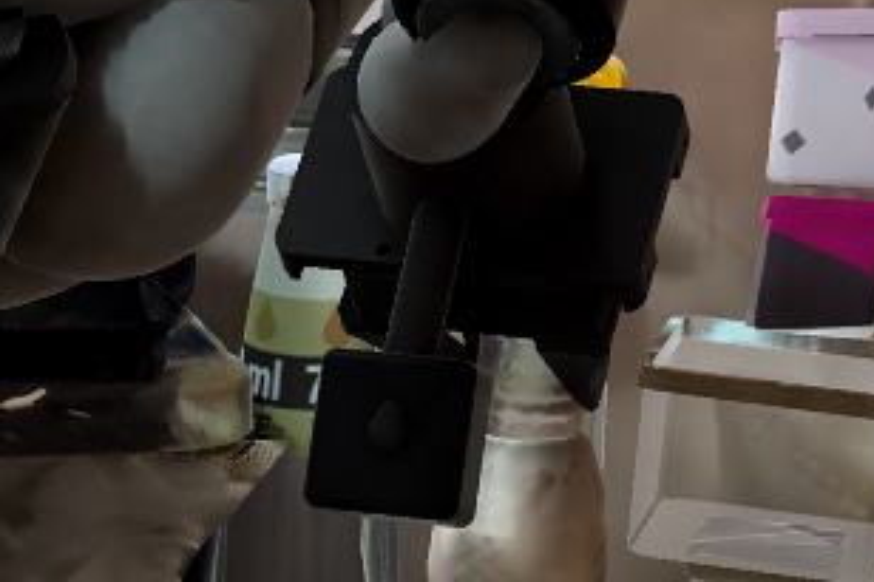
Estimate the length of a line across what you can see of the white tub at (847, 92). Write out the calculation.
Physical size: about 5.6 cm
Opposite edges: (856, 189), (867, 8)
Size in the image = sqrt((867 - 856)^2 + (189 - 8)^2) = 181 px
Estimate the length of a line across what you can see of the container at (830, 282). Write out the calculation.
Physical size: about 4.2 cm
Opposite edges: (821, 334), (831, 199)
Size in the image = sqrt((831 - 821)^2 + (334 - 199)^2) = 135 px
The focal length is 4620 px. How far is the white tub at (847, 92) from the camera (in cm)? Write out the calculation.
Depth = focal length * physical size / size in the image = 4620 * 5.6 / 181 = 142.9 cm
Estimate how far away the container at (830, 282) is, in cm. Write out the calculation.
Depth = focal length * physical size / size in the image = 4620 * 4.2 / 135 = 143.7 cm
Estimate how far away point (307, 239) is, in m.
1.241
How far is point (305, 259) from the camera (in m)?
1.240
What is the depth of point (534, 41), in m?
1.145
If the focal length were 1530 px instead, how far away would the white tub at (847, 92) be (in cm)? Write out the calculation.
Depth = focal length * physical size / size in the image = 1530 * 5.6 / 181 = 47.3 cm
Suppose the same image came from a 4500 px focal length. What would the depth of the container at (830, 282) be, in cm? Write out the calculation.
Depth = focal length * physical size / size in the image = 4500 * 4.2 / 135 = 140.0 cm
